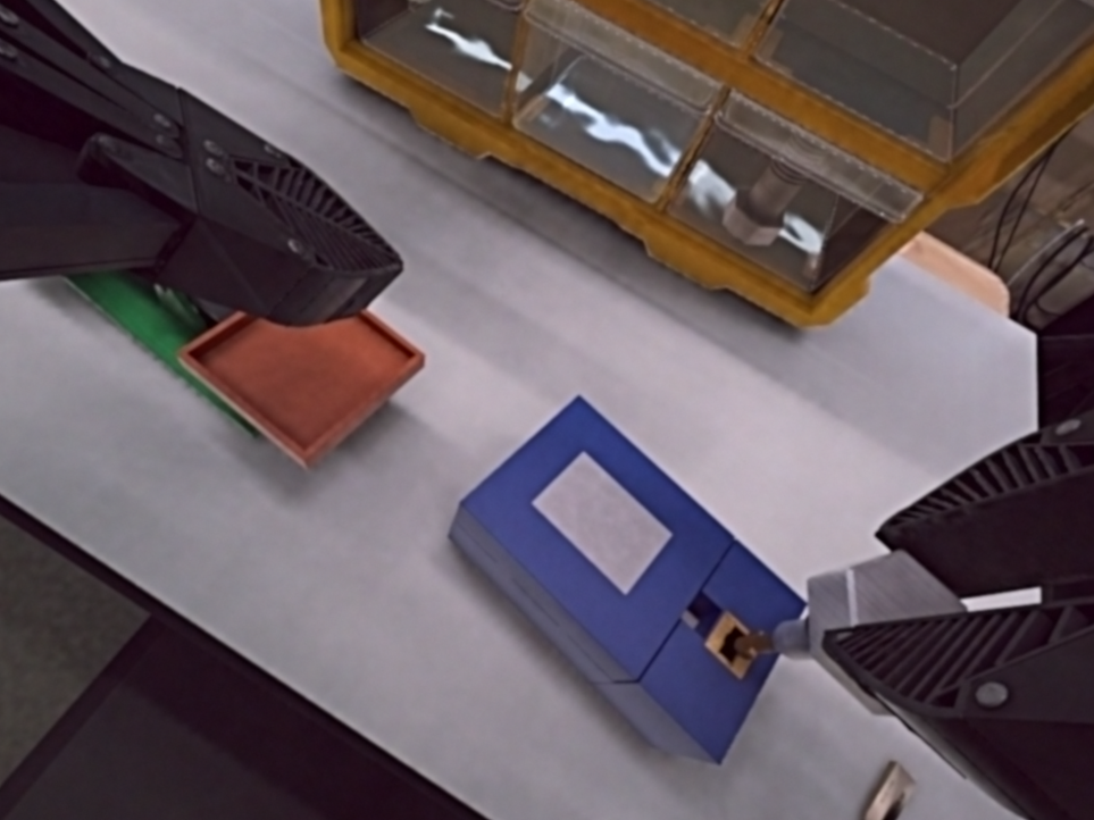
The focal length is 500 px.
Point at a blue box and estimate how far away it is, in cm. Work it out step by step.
Position in the image: (611, 617)
Edges: (501, 464), (756, 699)
Span in pixels = sqrt((756 - 501)^2 + (699 - 464)^2) = 347 px
True span: about 13.0 cm
Depth = focal length * true span / span in pixels = 500 * 13.0 / 347 = 18.7 cm
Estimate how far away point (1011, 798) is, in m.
0.086
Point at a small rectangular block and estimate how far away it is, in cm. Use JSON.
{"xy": [885, 800], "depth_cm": 22.7}
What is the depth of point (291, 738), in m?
0.493
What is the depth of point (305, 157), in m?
0.324
